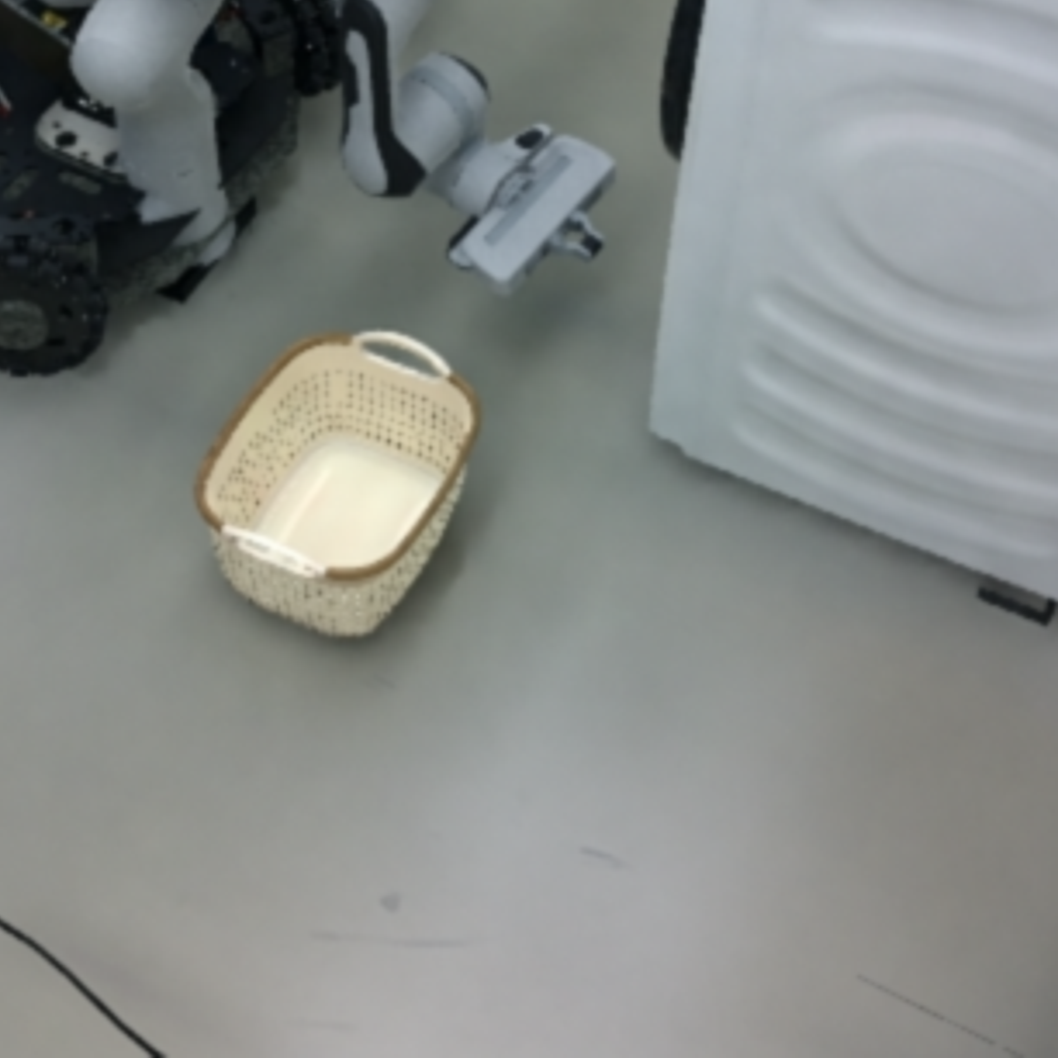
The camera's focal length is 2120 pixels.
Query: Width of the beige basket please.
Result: 0.25 m
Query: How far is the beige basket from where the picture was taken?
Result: 2.24 m
